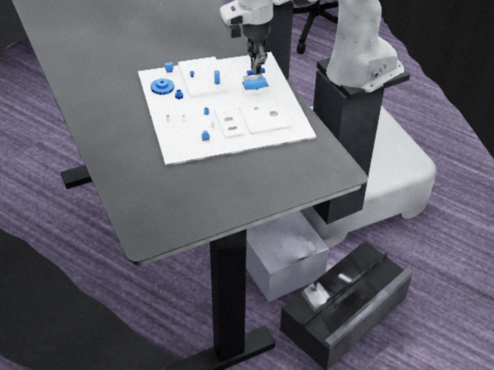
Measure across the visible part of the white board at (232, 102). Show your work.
True size ≈ 38.3 cm
Opposite edges: (151, 117), (292, 92)
Size in the image = √((292 - 151)² + (117 - 92)²) = 143 px
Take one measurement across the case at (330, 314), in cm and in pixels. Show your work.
True size ≈ 41.6 cm
Opposite edges: (297, 345), (391, 259)
Size in the image = √((391 - 297)² + (345 - 259)²) = 127 px
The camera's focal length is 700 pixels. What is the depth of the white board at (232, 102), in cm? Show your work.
Distance = focal length · true size / size in the image = 700 · 38.3 / 143 = 187.5 cm
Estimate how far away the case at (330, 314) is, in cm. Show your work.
Distance = focal length · true size / size in the image = 700 · 41.6 / 127 = 229.3 cm
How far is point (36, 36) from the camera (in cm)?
203.7
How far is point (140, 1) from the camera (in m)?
2.207
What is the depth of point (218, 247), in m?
1.732
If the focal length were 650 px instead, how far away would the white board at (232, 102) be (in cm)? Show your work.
Distance = focal length · true size / size in the image = 650 · 38.3 / 143 = 174.1 cm
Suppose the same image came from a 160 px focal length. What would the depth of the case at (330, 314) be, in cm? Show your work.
Distance = focal length · true size / size in the image = 160 · 41.6 / 127 = 52.4 cm
